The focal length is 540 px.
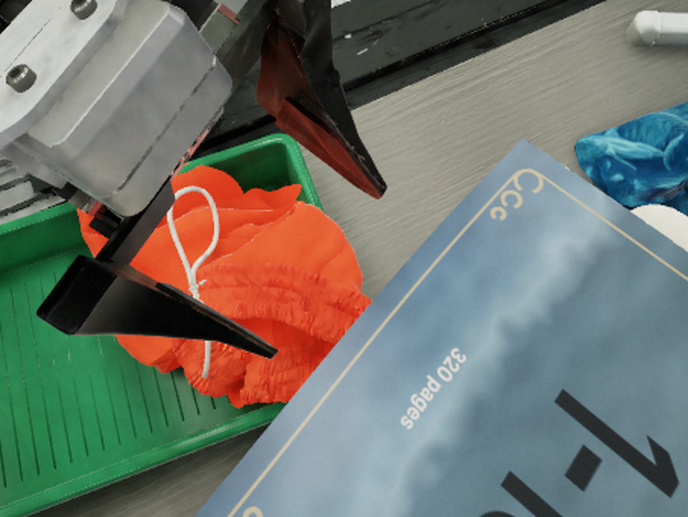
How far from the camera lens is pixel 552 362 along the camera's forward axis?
0.133m

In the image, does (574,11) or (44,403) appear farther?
(574,11)

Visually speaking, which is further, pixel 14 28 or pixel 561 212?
pixel 561 212

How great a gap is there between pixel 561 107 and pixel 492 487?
55.5 centimetres

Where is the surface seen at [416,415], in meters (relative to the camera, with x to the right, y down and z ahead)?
(0.017, 0.037, 0.127)

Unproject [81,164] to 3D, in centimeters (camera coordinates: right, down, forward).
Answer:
(-5.1, -1.8, 10.5)

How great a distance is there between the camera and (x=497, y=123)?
584 millimetres

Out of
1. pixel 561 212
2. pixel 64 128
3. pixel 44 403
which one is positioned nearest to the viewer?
pixel 64 128

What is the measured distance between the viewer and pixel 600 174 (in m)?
0.558

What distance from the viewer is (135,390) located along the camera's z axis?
0.494 meters

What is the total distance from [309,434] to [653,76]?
641 millimetres

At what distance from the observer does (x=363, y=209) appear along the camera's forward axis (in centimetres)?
55.4

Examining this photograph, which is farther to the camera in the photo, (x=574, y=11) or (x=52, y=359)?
(x=574, y=11)

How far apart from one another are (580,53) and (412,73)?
19.2 cm

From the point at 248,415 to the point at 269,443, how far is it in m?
0.319

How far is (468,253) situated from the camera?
0.143 metres

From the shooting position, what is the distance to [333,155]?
26.0 centimetres

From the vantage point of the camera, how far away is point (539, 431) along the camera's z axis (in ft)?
0.416

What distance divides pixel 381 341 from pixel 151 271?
0.391m

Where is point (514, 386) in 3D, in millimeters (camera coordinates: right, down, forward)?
(41, 31, 130)

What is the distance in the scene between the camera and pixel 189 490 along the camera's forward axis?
0.467 metres

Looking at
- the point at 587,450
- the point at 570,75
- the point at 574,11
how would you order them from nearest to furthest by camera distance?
1. the point at 587,450
2. the point at 570,75
3. the point at 574,11

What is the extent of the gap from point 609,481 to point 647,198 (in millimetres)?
476
